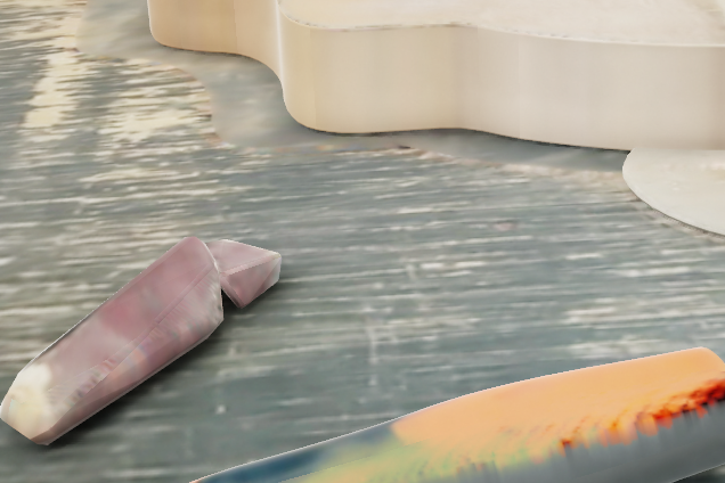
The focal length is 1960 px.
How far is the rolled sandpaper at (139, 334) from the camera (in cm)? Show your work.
Physical size ≈ 2.4 cm
Edges: (109, 297), (165, 367)
Size in the image = √((165 − 109)² + (367 − 297)²) = 90 px
Depth = focal length × physical size ÷ size in the image = 1960 × 2.4 ÷ 90 = 52.3 cm
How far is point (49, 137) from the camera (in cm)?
67.4
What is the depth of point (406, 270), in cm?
56.3
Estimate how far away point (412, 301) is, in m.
0.544
